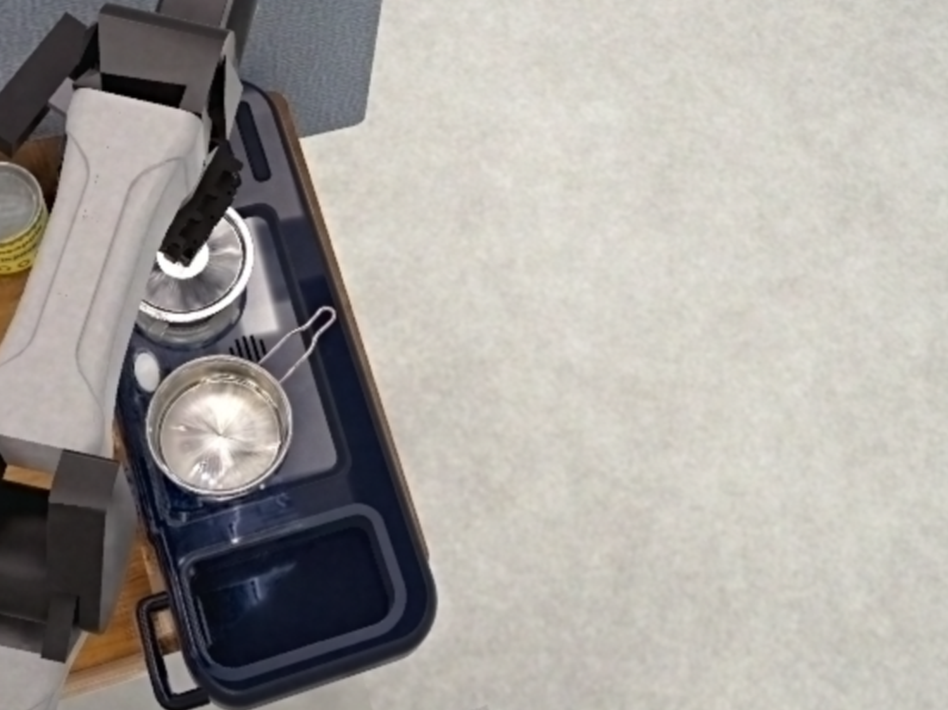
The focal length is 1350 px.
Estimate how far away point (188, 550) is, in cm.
91.6
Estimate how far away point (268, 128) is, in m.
1.06
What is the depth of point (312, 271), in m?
1.01
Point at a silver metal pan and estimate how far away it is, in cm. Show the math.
Position in the image: (221, 447)
Endpoints: (231, 355), (277, 467)
Span in the image = sqrt((277 - 231)^2 + (467 - 355)^2) = 121 px
Actual span: about 8.6 cm
Depth = focal length * actual span / span in the image = 1350 * 8.6 / 121 = 96.0 cm
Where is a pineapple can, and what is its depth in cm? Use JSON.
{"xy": [21, 254], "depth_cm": 100.8}
